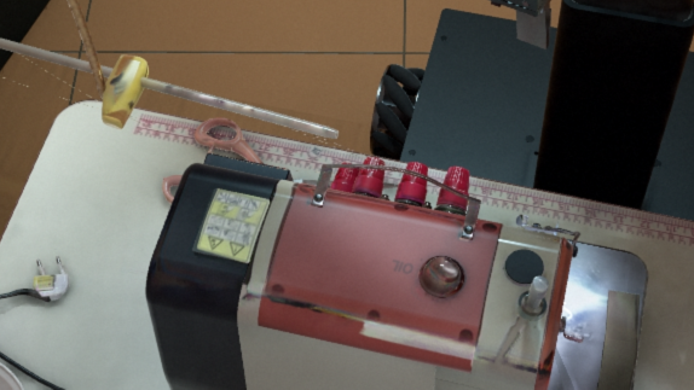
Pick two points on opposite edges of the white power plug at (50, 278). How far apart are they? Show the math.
Physical size ≈ 3.3 cm
Edge pixels: (33, 282), (68, 275)
Apparent size = √((68 − 33)² + (282 − 275)²) = 36 px
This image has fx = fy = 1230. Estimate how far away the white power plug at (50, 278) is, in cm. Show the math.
Depth = focal length × physical size ÷ apparent size = 1230 × 3.3 ÷ 36 = 112.8 cm
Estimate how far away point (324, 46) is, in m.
2.256
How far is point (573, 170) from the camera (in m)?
1.523
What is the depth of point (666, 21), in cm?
125.6
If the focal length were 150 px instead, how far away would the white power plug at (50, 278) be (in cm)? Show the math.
Depth = focal length × physical size ÷ apparent size = 150 × 3.3 ÷ 36 = 13.8 cm
